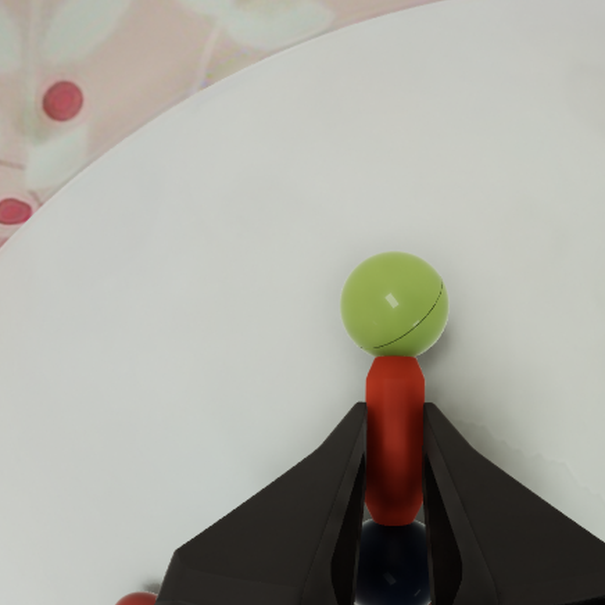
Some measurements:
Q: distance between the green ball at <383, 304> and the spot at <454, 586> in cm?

Approximately 7.6 cm

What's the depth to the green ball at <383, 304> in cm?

Approximately 10.4 cm

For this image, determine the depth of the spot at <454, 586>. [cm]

Approximately 7.0 cm

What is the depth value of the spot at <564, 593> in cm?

Approximately 2.8 cm

